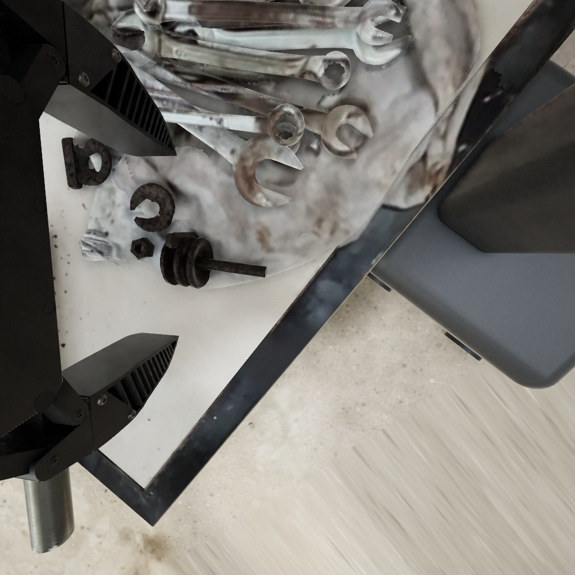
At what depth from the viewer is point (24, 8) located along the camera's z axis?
0.07 m

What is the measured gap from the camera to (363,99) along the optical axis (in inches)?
6.59

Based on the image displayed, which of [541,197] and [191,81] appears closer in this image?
[191,81]

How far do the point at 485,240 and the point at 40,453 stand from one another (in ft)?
1.86

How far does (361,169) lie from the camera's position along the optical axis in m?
0.17

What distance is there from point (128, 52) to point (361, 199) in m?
0.17

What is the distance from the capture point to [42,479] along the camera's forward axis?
8.6cm

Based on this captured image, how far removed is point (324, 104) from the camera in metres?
0.17

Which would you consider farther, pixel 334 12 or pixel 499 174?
pixel 499 174

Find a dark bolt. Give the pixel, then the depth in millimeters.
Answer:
(191, 256), 165 millimeters

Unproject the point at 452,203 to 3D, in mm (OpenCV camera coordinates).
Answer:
(269, -137, 468)

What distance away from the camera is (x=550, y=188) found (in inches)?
10.35

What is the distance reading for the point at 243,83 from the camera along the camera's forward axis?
0.579 feet

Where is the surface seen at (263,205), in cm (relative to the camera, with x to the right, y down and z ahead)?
(-1.5, -5.1, 17.8)

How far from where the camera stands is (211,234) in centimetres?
18.6

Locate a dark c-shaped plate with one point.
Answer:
(159, 197)

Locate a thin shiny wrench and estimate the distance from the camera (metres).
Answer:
[176, 117], 0.170 metres

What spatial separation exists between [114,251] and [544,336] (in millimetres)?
693

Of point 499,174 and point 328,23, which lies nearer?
point 328,23

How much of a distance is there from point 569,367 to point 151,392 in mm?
721
